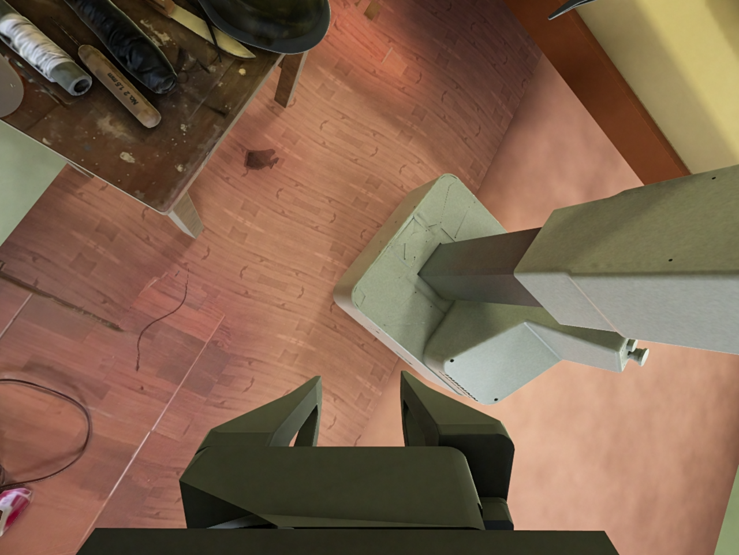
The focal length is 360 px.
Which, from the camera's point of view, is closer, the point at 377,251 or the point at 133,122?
the point at 133,122

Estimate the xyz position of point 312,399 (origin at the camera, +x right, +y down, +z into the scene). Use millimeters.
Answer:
(-23, 49, 148)

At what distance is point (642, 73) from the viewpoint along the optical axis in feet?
3.30

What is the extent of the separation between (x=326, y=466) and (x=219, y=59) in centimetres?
47.7

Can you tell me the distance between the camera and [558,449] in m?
1.54

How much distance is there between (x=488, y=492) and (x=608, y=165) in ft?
6.49

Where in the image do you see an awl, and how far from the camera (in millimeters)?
[106, 67], 369 millimeters

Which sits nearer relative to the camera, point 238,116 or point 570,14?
point 238,116

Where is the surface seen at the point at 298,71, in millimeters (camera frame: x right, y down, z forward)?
(-186, -541, 956)

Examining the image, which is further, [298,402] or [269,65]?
[269,65]

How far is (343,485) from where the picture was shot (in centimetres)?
8.6

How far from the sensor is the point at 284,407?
0.12 m

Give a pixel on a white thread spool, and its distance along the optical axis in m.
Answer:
[55, 62], 0.347 m

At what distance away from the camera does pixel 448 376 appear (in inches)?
37.83

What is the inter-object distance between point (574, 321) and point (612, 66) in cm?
82.7

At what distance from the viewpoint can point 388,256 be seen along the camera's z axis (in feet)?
3.30

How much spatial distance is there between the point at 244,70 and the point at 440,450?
1.583 feet

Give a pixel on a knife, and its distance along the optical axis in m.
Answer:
(172, 11), 0.404 m

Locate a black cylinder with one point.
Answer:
(105,28)

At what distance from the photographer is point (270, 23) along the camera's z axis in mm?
408

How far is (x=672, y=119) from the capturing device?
1.06 metres
